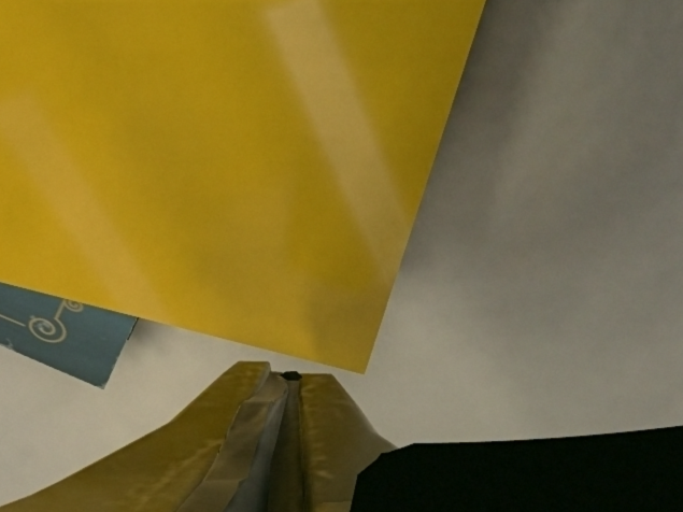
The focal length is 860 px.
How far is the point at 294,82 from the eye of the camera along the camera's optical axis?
0.365 feet

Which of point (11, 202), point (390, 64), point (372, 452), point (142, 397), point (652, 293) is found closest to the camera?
point (372, 452)

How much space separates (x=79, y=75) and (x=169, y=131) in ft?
0.046

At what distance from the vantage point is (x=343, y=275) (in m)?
0.130

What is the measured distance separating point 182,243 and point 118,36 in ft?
0.110

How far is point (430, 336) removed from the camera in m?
0.172

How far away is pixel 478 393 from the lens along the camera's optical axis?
0.180 meters

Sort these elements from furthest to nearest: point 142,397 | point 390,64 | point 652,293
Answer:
point 142,397
point 652,293
point 390,64

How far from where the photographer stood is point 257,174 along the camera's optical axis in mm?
121

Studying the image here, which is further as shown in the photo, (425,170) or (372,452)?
(425,170)

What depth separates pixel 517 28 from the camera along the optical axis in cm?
13.1

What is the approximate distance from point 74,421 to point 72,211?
9.2 cm

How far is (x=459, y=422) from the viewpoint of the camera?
18.6cm

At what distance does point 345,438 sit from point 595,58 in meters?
0.080

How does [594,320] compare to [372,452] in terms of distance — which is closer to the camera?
[372,452]

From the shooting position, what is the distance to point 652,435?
1.7cm

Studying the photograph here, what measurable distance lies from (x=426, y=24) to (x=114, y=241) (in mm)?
60

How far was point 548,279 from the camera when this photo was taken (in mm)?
159

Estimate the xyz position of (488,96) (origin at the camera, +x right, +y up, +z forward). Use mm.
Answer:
(24, 26, 139)

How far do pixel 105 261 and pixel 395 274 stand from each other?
0.046 m

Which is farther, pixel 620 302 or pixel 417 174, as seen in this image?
pixel 620 302

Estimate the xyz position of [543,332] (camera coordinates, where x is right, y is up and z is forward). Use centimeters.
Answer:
(3.9, -1.5, 16.7)

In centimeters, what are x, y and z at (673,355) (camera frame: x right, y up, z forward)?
(6.4, -1.9, 16.6)
